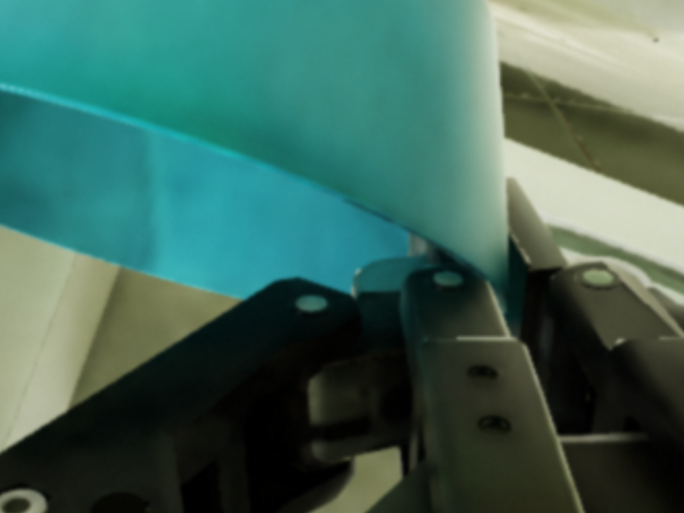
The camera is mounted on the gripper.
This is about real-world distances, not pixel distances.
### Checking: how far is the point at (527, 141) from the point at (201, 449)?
309 millimeters

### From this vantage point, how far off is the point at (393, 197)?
112 millimeters

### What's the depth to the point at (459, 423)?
92 millimeters

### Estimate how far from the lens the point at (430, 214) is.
117 millimeters

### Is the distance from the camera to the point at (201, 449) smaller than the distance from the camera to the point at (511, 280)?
Yes

